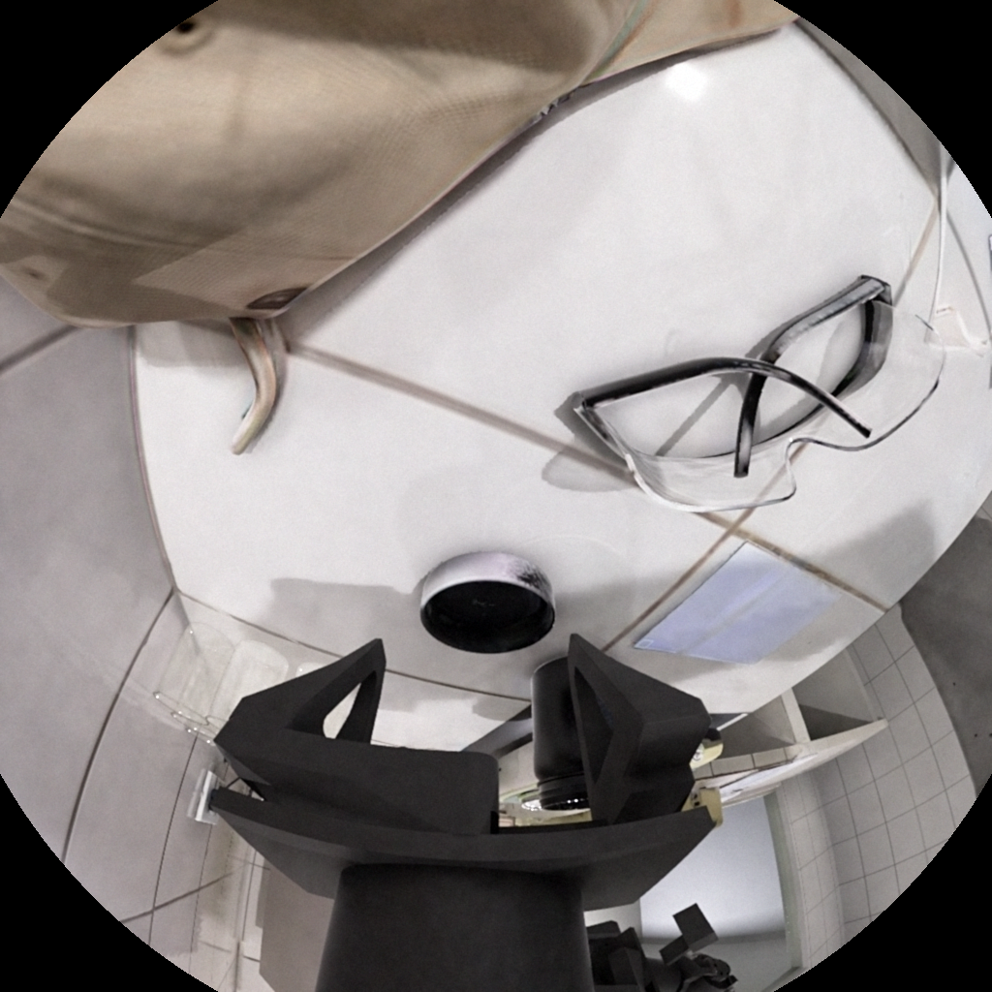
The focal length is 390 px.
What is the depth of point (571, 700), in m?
0.203
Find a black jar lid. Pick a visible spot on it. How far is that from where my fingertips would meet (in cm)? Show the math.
Where the fingertips would meet: pixel (475, 650), depth ~ 15.4 cm
Black jar lid: pixel (486, 582), depth ~ 18.3 cm
Ahead = object depth - fingertip depth = 18.3 - 15.4 = 2.9 cm
Right of the fingertips ~ 0.4 cm
Down from the fingertips ~ -2.3 cm
Straight-line distance = sqrt(ahead**2 + right**2 + down**2) = sqrt(2.9**2 + 0.4**2 + (-2.3)**2) = 3.7 cm
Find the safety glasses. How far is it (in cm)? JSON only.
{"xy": [851, 423], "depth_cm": 8.8}
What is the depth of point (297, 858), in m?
0.053
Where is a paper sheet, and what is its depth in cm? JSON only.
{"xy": [762, 600], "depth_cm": 20.1}
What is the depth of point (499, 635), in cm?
20.6
